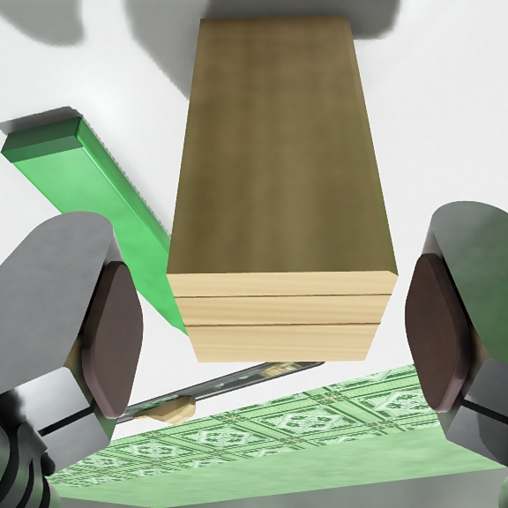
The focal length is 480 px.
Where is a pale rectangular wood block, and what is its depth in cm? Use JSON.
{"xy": [312, 253], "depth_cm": 9.8}
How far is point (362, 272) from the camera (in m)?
0.096
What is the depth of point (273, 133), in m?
0.119
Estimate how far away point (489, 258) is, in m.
0.103
